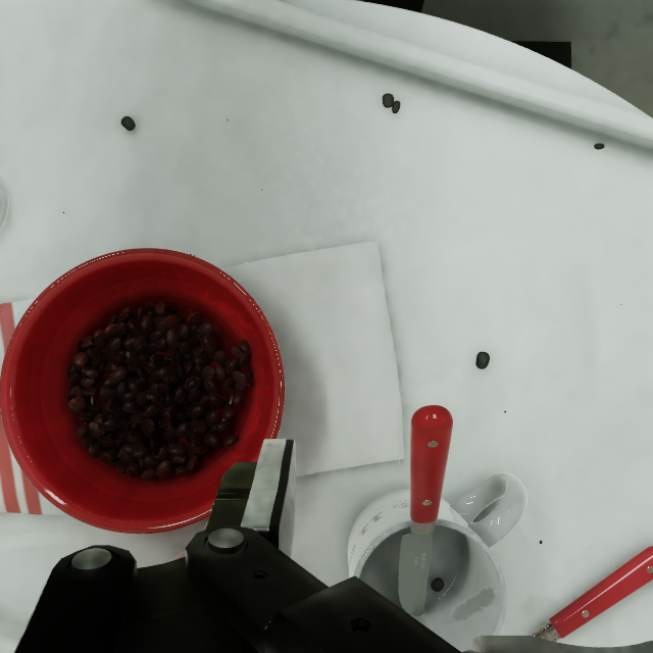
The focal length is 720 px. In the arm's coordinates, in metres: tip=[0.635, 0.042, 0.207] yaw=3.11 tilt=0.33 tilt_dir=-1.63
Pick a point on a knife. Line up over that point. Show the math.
Knife: pixel (428, 471)
Where the gripper would land: (417, 420)
Error right in the image ≈ 0.008 m
Error up in the image ≈ -0.025 m
Image right, in the arm's axes = (cos(yaw), sin(yaw)) = (cos(3.11), sin(3.11)) = (-1.000, 0.032)
Image up, in the arm's axes = (-sin(yaw), cos(yaw)) = (-0.032, -1.000)
Move = error right × image right + error up × image up = 0.008 × (-1.000, 0.032) + (-0.025) × (-0.032, -1.000) = (-0.007, 0.025) m
New position = tip + move = (0.635, 0.042) + (-0.007, 0.025) = (0.628, 0.067) m
Length of the move = √((-0.007)² + 0.025²) = 0.026 m
Lined up before the move (within 0.02 m)? 0.026 ≥ 0.02, so no
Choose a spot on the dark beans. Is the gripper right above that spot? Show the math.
Dark beans: pixel (167, 399)
Where the gripper would land: (417, 420)
Error right in the image ≈ -0.139 m
Error up in the image ≈ -0.002 m
Image right, in the arm's axes = (cos(yaw), sin(yaw)) = (cos(3.11), sin(3.11)) = (-1.000, 0.032)
Image up, in the arm's axes = (-sin(yaw), cos(yaw)) = (-0.032, -1.000)
Move = error right × image right + error up × image up = -0.139 × (-1.000, 0.032) + (-0.002) × (-0.032, -1.000) = (0.139, -0.002) m
New position = tip + move = (0.635, 0.042) + (0.139, -0.002) = (0.774, 0.040) m
Length of the move = √(0.139² + (-0.002)²) = 0.139 m
Lined up (within 0.02 m)? 0.139 ≥ 0.02, so no
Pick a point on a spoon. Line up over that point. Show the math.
Spoon: pixel (636, 566)
Where the gripper would land: (417, 420)
Error right in the image ≈ 0.158 m
Error up in the image ≈ -0.099 m
Image right, in the arm's axes = (cos(yaw), sin(yaw)) = (cos(3.11), sin(3.11)) = (-1.000, 0.032)
Image up, in the arm's axes = (-sin(yaw), cos(yaw)) = (-0.032, -1.000)
Move = error right × image right + error up × image up = 0.158 × (-1.000, 0.032) + (-0.099) × (-0.032, -1.000) = (-0.155, 0.104) m
New position = tip + move = (0.635, 0.042) + (-0.155, 0.104) = (0.480, 0.146) m
Length of the move = √((-0.155)² + 0.104²) = 0.187 m
Lined up before the move (within 0.02 m)? 0.187 ≥ 0.02, so no
